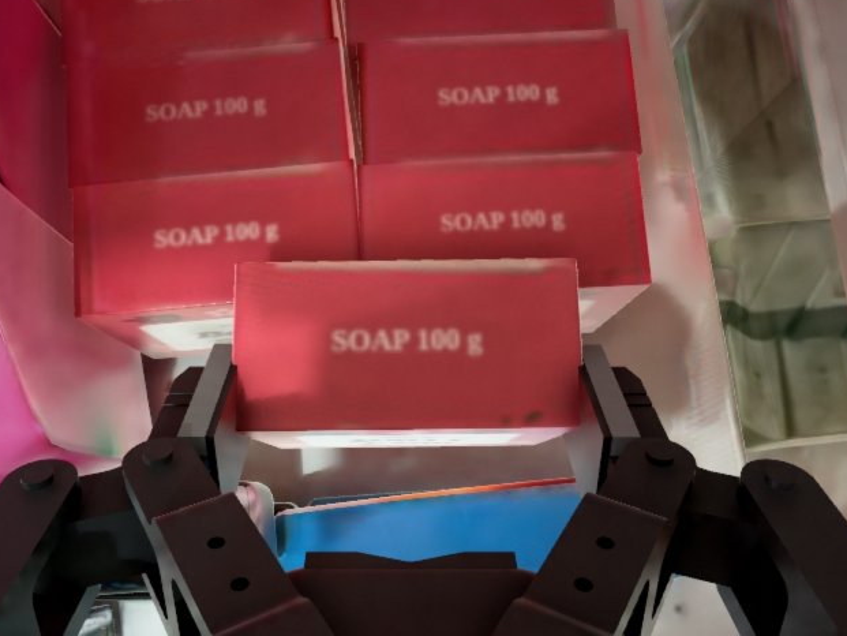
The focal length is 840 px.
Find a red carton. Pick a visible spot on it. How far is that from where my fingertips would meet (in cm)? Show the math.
Where the fingertips would meet: at (407, 378), depth ~ 18.8 cm
Red carton: at (392, 350), depth ~ 17.2 cm
Ahead = object depth - fingertip depth = 17.2 - 18.8 = -1.6 cm
Right of the fingertips ~ -0.3 cm
Down from the fingertips ~ -0.7 cm
Total distance = sqrt(ahead**2 + right**2 + down**2) = sqrt((-1.6)**2 + (-0.3)**2 + (-0.7)**2) = 1.8 cm
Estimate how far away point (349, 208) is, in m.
0.211
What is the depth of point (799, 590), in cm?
11.9
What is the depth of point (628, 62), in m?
0.219
